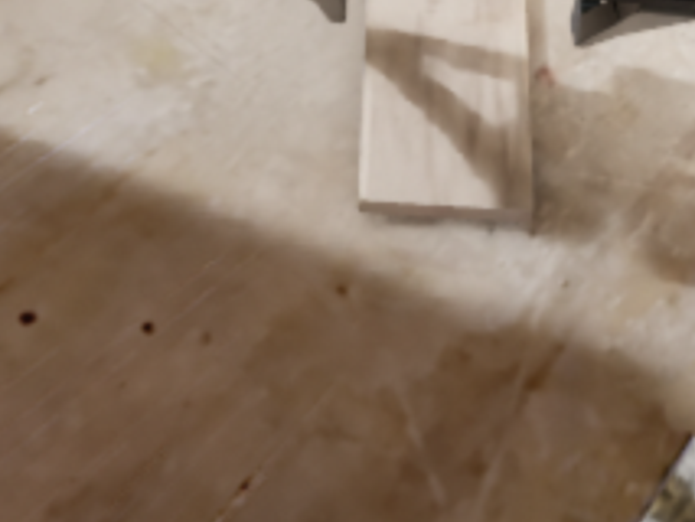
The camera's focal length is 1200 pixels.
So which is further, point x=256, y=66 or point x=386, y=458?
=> Point x=256, y=66
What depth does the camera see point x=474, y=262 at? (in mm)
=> 386 mm
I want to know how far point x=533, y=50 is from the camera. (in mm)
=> 434 mm
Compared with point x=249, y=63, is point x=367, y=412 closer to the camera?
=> Yes
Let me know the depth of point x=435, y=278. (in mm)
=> 382 mm
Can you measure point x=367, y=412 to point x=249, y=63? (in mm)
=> 133 mm
